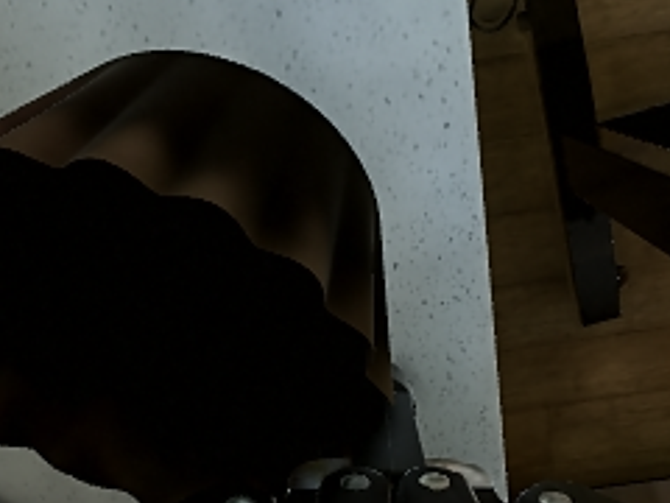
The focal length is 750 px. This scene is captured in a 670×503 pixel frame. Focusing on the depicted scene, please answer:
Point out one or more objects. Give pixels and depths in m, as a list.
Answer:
- dark fluted cup (68, 236): 0.224 m

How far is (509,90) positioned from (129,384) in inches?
48.85

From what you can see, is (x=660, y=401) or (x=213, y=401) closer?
(x=213, y=401)

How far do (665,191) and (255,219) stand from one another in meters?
0.800

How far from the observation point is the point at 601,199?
3.567 ft

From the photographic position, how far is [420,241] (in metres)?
0.485

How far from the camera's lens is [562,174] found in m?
1.281

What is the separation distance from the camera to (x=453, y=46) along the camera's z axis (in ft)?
1.498

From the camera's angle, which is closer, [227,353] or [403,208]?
[227,353]

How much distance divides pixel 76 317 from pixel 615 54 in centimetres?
131.2

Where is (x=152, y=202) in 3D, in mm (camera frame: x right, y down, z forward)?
(-50, -13, 211)

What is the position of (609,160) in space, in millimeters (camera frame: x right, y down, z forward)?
(364, -117, 1010)

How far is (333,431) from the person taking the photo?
19.3cm

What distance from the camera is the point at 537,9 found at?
1220 millimetres

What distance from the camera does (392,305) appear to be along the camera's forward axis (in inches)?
19.51

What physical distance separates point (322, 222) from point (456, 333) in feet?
1.214

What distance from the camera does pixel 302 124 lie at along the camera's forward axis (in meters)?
0.172

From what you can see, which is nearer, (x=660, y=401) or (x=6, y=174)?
(x=6, y=174)
